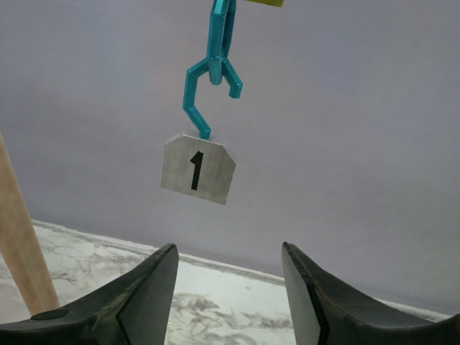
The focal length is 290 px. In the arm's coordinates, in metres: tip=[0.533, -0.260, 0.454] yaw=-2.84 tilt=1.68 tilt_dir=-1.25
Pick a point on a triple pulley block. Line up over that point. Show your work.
Triple pulley block: pixel (221, 37)
Going straight down, the gripper lands: below the image
Error right in the image ~ -0.016 m
Error up in the image ~ 0.005 m
Image right, in the arm's axes = (cos(yaw), sin(yaw)) = (cos(-2.84), sin(-2.84)) = (-0.955, -0.297)
Image up, in the arm's axes = (-sin(yaw), cos(yaw)) = (0.297, -0.955)
Move = error right * image right + error up * image up = -0.016 * (-0.955, -0.297) + 0.005 * (0.297, -0.955) = (0.017, 0.000) m
New position = tip + move = (0.533, -0.260) + (0.017, 0.000) = (0.550, -0.260) m
Distance to move = sqrt(0.017**2 + 0.000**2) = 0.017 m
Lined up before moving (within 0.02 m)? 0.017 < 0.02, so yes
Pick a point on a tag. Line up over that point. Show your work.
Tag: pixel (184, 172)
Going straight down, the gripper lands: below the image
Error right in the image ~ -0.025 m
Error up in the image ~ 0.016 m
Image right, in the arm's axes = (cos(yaw), sin(yaw)) = (cos(-2.84), sin(-2.84)) = (-0.955, -0.297)
Image up, in the arm's axes = (-sin(yaw), cos(yaw)) = (0.297, -0.955)
Move = error right * image right + error up * image up = -0.025 * (-0.955, -0.297) + 0.016 * (0.297, -0.955) = (0.029, -0.008) m
New position = tip + move = (0.533, -0.260) + (0.029, -0.008) = (0.562, -0.268) m
Distance to move = sqrt(0.029**2 + (-0.008)**2) = 0.030 m
Lined up before moving (within 0.02 m)? 0.030 >= 0.02, so no
